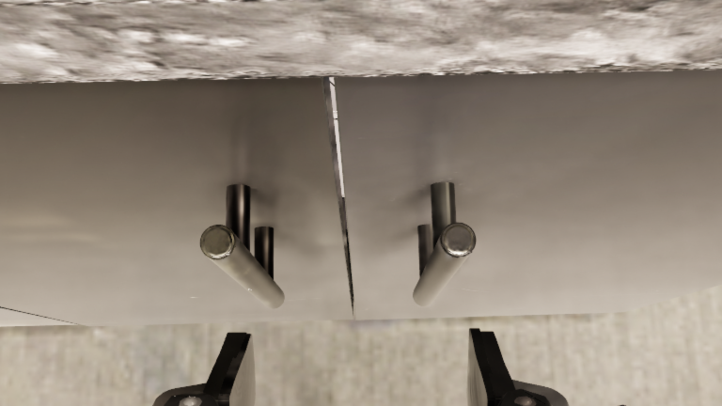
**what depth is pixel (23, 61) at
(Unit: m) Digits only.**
0.145

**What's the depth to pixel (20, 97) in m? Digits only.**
0.196

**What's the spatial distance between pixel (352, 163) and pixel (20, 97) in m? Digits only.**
0.107

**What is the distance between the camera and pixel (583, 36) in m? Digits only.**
0.139

